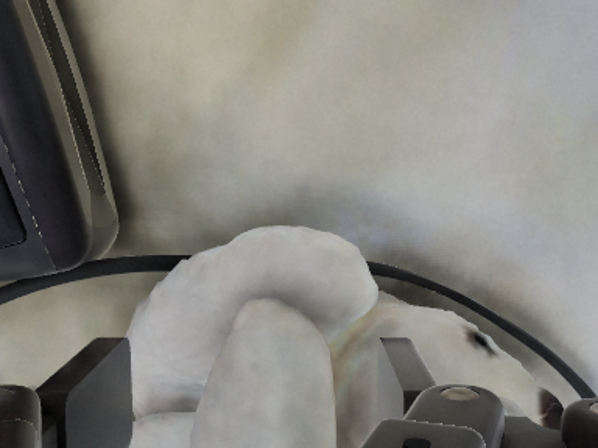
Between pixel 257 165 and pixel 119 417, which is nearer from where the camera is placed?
pixel 119 417

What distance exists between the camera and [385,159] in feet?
0.621

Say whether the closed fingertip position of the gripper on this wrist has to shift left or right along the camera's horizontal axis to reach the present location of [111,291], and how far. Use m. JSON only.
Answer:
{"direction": "left", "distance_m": 0.047}

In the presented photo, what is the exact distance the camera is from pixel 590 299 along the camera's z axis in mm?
219

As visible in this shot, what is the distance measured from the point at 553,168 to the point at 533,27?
0.039m

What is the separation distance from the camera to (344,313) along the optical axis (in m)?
0.163

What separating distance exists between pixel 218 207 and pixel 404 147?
53mm

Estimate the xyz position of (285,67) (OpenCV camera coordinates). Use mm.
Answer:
(-3, -40, 188)

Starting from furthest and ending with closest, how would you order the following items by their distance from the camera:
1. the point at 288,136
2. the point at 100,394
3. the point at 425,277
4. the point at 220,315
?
1. the point at 425,277
2. the point at 288,136
3. the point at 220,315
4. the point at 100,394

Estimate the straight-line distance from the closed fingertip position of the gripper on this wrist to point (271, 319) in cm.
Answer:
1.3

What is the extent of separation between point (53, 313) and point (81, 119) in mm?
62

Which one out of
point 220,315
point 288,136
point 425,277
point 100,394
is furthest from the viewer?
point 425,277

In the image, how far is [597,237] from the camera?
21.1 cm

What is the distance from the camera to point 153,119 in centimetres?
19.9

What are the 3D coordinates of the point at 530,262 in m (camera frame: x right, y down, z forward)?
(0.068, 0.011, 0.213)

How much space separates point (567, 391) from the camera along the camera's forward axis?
0.228 m

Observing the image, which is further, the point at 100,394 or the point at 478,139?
the point at 478,139

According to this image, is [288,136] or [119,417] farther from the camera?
[288,136]

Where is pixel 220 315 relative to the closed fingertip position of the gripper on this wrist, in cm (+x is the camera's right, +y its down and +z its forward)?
(-0.9, -1.2, 1.7)

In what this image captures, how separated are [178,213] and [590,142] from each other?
0.116 m

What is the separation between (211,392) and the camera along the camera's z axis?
0.145 meters

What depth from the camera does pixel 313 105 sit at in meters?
0.187

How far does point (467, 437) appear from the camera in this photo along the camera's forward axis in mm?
75

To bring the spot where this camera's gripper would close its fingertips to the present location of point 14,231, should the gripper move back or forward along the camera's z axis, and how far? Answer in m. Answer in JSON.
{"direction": "forward", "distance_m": 0.026}

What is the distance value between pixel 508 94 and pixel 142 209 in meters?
0.104

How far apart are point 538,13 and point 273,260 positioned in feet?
0.298

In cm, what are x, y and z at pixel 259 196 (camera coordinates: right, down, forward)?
(-1.1, -0.7, 19.5)
